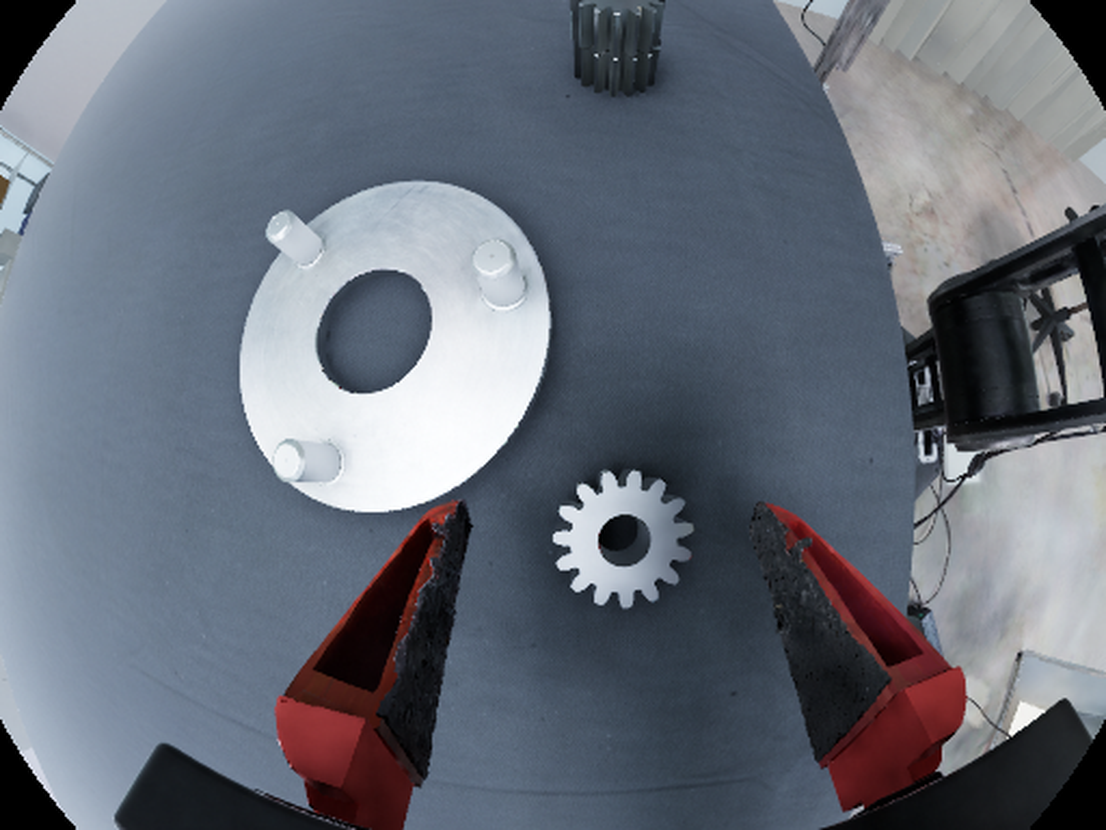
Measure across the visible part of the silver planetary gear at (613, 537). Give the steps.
Physical size ≈ 3.7 cm
Edges: (553, 533), (678, 542)
Size in pixels = √((678 − 553)² + (542 − 533)²) = 125 px
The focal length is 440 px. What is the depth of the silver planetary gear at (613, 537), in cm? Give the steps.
Depth = focal length × physical size ÷ size in pixels = 440 × 3.7 ÷ 125 = 13.0 cm
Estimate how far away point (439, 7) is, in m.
0.19
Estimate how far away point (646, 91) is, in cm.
17.2
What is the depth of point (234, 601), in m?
0.15
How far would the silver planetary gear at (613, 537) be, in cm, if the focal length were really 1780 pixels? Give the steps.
Depth = focal length × physical size ÷ size in pixels = 1780 × 3.7 ÷ 125 = 52.7 cm
